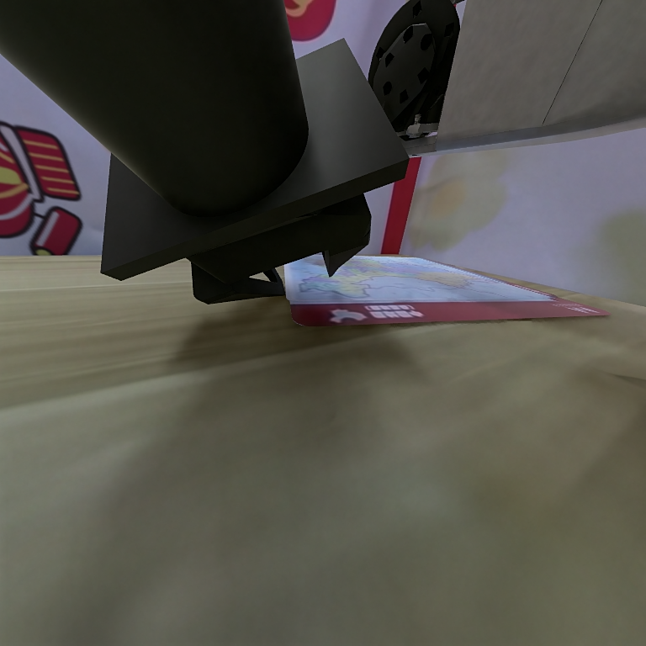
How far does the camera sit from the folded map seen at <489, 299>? Maybe 0.179 m.
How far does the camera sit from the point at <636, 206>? Maybe 0.204 m.
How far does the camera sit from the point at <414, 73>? Maybe 0.130 m.
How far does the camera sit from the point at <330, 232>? Maybe 0.075 m.
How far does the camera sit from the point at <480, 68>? Maybe 0.107 m.
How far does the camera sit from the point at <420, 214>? Maybe 0.432 m.
